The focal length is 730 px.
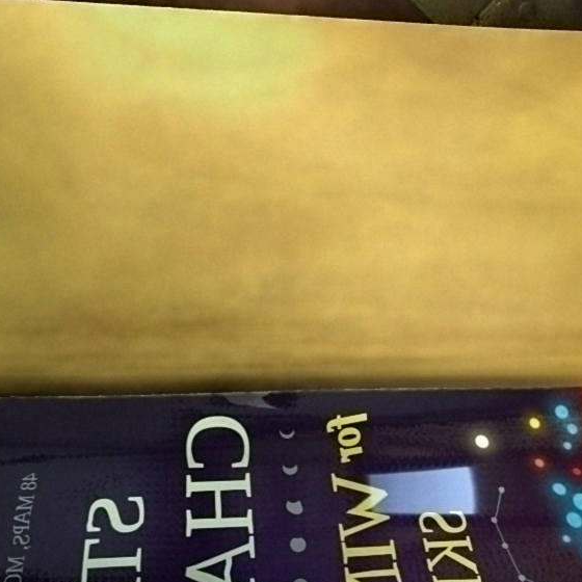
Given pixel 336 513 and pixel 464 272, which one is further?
pixel 464 272

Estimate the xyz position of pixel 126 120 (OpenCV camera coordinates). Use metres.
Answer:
(-0.043, -0.044, 0.189)

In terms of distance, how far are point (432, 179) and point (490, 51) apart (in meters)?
0.038

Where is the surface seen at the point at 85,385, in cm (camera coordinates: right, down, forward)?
(-5.7, 2.6, 20.2)

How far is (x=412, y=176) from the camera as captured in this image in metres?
0.202

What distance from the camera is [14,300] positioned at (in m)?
0.192

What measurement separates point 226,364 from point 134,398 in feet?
0.087

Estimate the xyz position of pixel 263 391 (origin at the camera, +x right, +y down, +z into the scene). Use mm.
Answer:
(-8, 29, 211)

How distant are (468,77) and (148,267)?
0.102 m

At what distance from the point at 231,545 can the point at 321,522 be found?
24 mm

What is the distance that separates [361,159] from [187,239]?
0.170 ft

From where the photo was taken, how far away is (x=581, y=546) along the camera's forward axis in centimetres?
18.8

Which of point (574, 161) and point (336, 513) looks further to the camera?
point (574, 161)

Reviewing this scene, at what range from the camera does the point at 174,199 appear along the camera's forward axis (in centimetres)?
19.4

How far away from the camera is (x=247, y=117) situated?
0.194m

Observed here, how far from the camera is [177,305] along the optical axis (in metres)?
0.198

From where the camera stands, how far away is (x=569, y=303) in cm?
21.5

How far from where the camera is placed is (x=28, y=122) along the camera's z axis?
0.608 feet

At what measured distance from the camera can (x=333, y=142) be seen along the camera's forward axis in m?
0.198

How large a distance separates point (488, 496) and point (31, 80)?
160 mm
